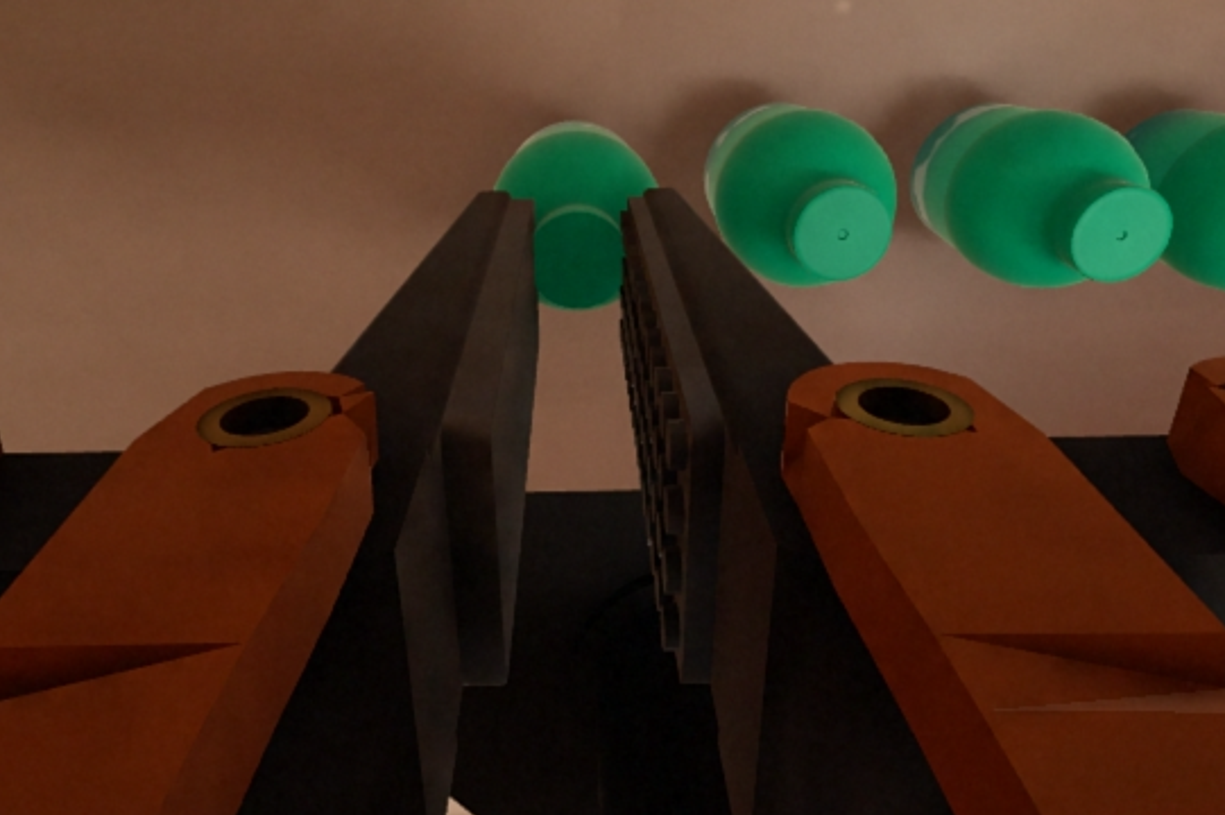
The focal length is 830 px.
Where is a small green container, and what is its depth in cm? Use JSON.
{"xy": [1092, 218], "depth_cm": 10.5}
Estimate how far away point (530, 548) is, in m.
0.573
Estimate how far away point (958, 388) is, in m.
0.040
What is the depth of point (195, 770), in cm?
2.2
